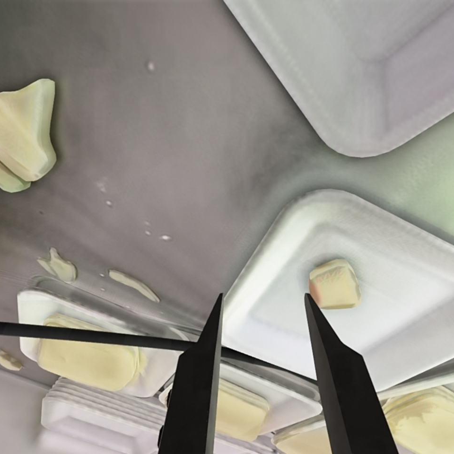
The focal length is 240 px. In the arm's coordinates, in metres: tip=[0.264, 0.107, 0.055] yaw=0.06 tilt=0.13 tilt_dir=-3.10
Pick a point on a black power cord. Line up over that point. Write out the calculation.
Black power cord: pixel (87, 337)
Where the gripper would land: (267, 262)
Error right in the image ≈ -0.125 m
Error up in the image ≈ -0.069 m
Image right, in the arm's axes = (cos(yaw), sin(yaw)) = (cos(0.06), sin(0.06)) = (0.998, 0.060)
Image up, in the arm's axes = (-sin(yaw), cos(yaw)) = (-0.060, 0.998)
Move = error right * image right + error up * image up = -0.125 * (0.998, 0.060) + (-0.069) * (-0.060, 0.998) = (-0.121, -0.076) m
Goal = tip + move = (0.264, 0.107) + (-0.121, -0.076) = (0.143, 0.031) m
Length of the move = sqrt((-0.121)^2 + (-0.076)^2) = 0.143 m
Lined up already (within 0.02 m)? 0.143 >= 0.02, so no
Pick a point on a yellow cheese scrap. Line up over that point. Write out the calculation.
Yellow cheese scrap: pixel (21, 139)
Where the gripper would land: (267, 262)
Error right in the image ≈ -0.131 m
Error up in the image ≈ 0.062 m
Image right, in the arm's axes = (cos(yaw), sin(yaw)) = (cos(0.06), sin(0.06)) = (0.998, 0.060)
Image up, in the arm's axes = (-sin(yaw), cos(yaw)) = (-0.060, 0.998)
Move = error right * image right + error up * image up = -0.131 * (0.998, 0.060) + 0.062 * (-0.060, 0.998) = (-0.134, 0.054) m
Goal = tip + move = (0.264, 0.107) + (-0.134, 0.054) = (0.130, 0.161) m
Length of the move = sqrt((-0.134)^2 + 0.054^2) = 0.144 m
Lined up already (within 0.02 m)? 0.144 >= 0.02, so no
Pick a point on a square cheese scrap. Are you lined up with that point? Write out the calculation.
Square cheese scrap: pixel (330, 288)
Where the gripper would land: (267, 262)
Error right in the image ≈ 0.039 m
Error up in the image ≈ -0.020 m
Image right, in the arm's axes = (cos(yaw), sin(yaw)) = (cos(0.06), sin(0.06)) = (0.998, 0.060)
Image up, in the arm's axes = (-sin(yaw), cos(yaw)) = (-0.060, 0.998)
Move = error right * image right + error up * image up = 0.039 * (0.998, 0.060) + (-0.020) * (-0.060, 0.998) = (0.040, -0.018) m
Goal = tip + move = (0.264, 0.107) + (0.040, -0.018) = (0.304, 0.089) m
Length of the move = sqrt(0.040^2 + (-0.018)^2) = 0.044 m
Lined up (within 0.02 m)? 0.044 >= 0.02, so no
